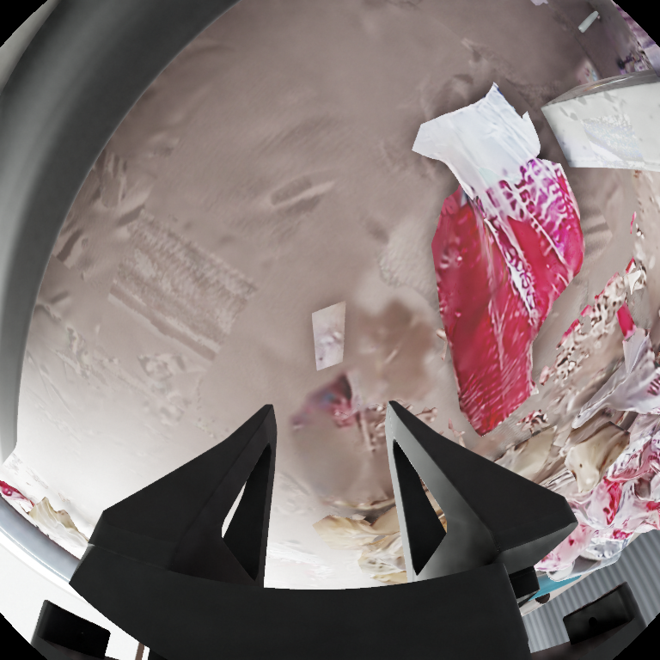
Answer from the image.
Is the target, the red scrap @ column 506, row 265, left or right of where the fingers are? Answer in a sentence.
The side of the gripper that the red scrap @ column 506, row 265 is on is the right.
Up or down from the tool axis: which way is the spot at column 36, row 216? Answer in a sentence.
To aim directly at the spot at column 36, row 216, the end effector must shift, in its own frame, up.
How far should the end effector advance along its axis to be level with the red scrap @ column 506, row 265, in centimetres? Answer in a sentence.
Moving straight along its axis, the tool tip reaches the level of the red scrap @ column 506, row 265 after 6.7 cm.
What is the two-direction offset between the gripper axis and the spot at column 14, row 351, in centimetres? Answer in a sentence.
The alignment correction needed for the spot at column 14, row 351 in the gripper frame is 20.8 cm left and 1.4 cm up.
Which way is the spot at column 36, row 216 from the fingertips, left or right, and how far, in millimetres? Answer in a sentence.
For the fingers to line up with the spot at column 36, row 216, the hand should shift 129 mm left.
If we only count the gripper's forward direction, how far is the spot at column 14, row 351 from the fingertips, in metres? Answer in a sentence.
To be level with the spot at column 14, row 351, the gripper must still advance 0.018 m.
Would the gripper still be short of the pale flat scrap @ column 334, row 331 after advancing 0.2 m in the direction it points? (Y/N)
N.
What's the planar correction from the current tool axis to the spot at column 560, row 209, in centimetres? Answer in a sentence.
The alignment correction needed for the spot at column 560, row 209 in the end effector's frame is 15.0 cm right and 8.6 cm up.
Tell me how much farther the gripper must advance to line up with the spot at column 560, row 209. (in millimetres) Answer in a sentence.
The gripper's remaining advance to be level with the spot at column 560, row 209 is 73 mm.
